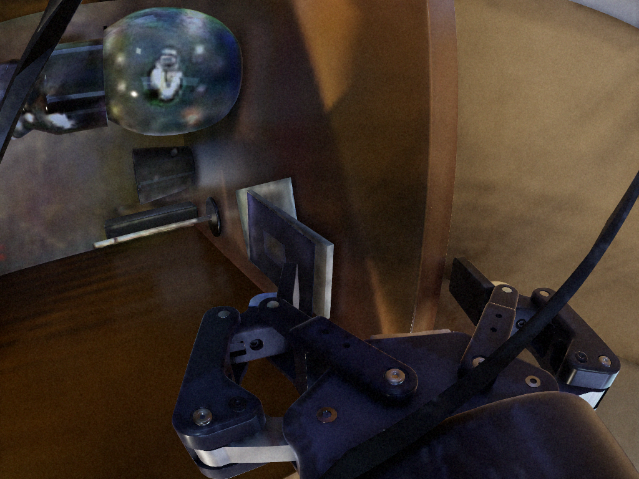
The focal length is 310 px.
| depth to the surface at (153, 221) | 34.6cm |
| depth to the glass vase located at (77, 85) | 12.5cm |
| depth to the rod stand located at (213, 221) | 30.8cm |
| depth to the small dark container located at (155, 165) | 31.1cm |
| depth to the surface at (163, 99) | 15.3cm |
| depth to the surface at (98, 384) | 13.9cm |
